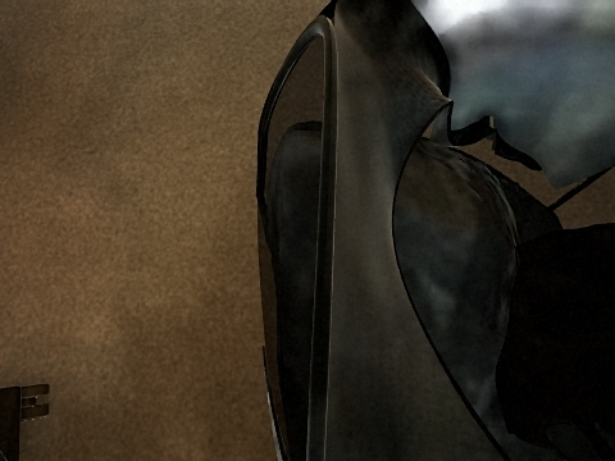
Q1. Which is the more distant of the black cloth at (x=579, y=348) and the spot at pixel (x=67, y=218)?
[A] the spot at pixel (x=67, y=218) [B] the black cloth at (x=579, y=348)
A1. A

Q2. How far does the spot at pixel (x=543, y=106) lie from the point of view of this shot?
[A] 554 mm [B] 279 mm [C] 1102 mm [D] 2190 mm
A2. B

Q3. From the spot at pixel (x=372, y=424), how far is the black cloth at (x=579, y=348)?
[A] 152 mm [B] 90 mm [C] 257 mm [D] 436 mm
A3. C

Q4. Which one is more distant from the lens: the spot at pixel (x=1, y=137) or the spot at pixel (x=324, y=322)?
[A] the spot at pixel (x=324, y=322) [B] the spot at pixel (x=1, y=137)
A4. B

